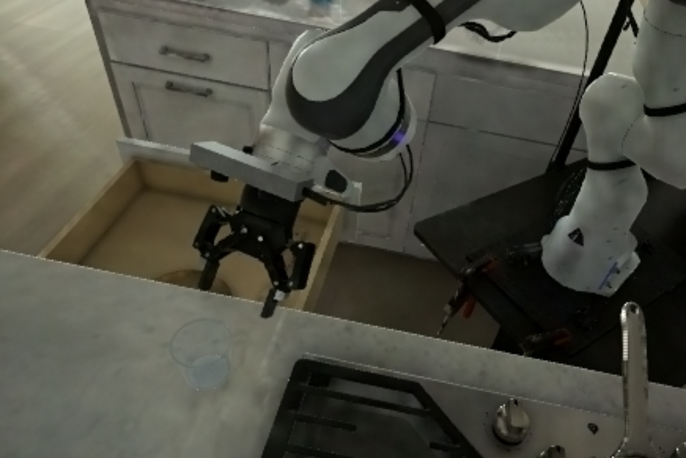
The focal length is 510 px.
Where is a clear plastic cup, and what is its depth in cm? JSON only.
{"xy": [206, 348], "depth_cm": 65.3}
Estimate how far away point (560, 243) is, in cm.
100.8
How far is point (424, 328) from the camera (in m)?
1.89
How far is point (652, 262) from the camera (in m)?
1.17
